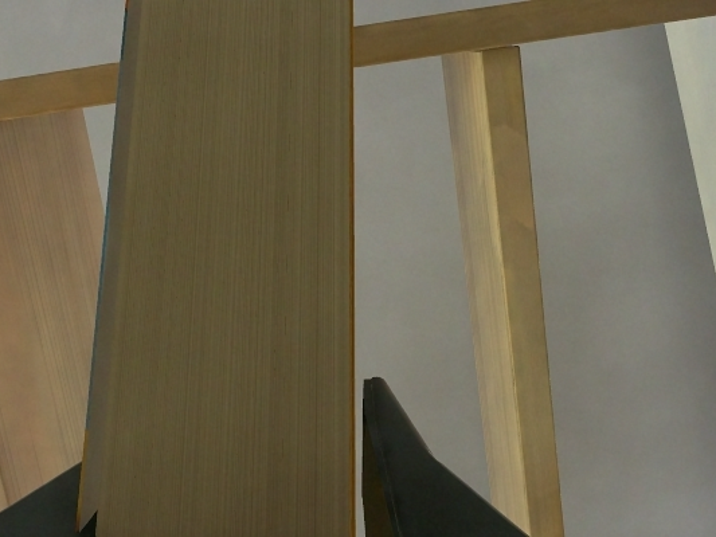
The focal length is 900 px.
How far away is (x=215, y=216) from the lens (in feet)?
0.29

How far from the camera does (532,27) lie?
31.0 centimetres

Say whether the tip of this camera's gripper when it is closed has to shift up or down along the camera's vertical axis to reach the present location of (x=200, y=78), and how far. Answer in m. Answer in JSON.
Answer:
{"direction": "up", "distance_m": 0.034}

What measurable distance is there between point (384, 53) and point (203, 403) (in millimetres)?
247

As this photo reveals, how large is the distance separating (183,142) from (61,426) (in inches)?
14.32

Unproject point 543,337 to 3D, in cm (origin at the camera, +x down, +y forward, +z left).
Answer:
(2.6, 34.1, -7.0)

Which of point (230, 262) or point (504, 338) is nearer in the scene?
point (230, 262)

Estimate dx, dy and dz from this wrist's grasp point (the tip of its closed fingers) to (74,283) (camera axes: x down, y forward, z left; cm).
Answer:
(-0.6, 32.7, 13.7)

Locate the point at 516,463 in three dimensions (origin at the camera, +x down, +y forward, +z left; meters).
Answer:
(0.082, 0.376, -0.066)

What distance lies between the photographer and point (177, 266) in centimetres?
8.7

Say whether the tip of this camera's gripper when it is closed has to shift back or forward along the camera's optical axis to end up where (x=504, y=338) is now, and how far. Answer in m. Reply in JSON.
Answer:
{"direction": "forward", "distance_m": 0.222}

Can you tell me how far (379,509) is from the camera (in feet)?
0.33

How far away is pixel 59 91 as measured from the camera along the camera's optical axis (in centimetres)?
31.7

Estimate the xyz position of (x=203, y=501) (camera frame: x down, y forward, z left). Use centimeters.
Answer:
(2.1, 8.0, 1.4)

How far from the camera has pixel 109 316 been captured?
0.291 ft

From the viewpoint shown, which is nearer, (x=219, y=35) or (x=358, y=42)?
(x=219, y=35)

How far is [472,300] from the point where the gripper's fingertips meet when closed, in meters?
0.38

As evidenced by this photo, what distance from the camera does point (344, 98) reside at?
9.4cm

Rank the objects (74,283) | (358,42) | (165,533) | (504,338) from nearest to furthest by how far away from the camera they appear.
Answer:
1. (165,533)
2. (358,42)
3. (504,338)
4. (74,283)

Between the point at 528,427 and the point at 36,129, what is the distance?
0.902 feet

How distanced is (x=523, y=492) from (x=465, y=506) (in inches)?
11.42

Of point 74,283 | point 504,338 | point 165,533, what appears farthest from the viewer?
point 74,283

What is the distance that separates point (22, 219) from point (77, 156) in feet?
0.31

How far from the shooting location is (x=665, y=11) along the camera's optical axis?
30.9 centimetres

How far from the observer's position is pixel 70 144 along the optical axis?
0.48m

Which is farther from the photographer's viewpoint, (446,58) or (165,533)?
(446,58)
